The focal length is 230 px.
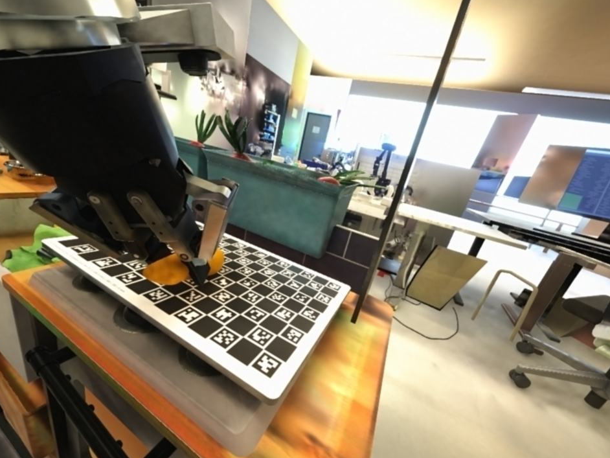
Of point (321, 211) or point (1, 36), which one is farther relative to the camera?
point (321, 211)

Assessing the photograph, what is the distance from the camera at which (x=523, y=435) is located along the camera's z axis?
81.6cm

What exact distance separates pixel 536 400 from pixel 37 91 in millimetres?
1631

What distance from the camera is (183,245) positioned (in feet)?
0.58

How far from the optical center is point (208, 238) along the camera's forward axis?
16.6 cm

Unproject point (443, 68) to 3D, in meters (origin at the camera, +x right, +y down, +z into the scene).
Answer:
(0.136, -0.156, 0.233)

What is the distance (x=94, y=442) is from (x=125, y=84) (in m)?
0.26

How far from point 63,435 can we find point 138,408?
0.36 meters

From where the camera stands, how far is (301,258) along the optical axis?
41.3 centimetres

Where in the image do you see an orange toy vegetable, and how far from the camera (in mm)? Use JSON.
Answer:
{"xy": [166, 274], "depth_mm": 177}

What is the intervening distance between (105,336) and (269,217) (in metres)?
0.24

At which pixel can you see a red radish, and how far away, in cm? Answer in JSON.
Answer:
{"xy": [232, 131], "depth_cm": 37.3}

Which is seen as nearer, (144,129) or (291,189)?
(144,129)

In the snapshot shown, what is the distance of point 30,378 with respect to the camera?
0.29 metres

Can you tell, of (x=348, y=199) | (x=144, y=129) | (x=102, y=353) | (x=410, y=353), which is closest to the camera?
(x=144, y=129)

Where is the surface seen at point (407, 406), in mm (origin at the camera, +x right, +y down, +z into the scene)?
(375, 647, 827)

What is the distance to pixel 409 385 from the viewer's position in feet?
3.00

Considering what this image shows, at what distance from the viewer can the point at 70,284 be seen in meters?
0.24

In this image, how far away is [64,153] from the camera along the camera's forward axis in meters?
0.11
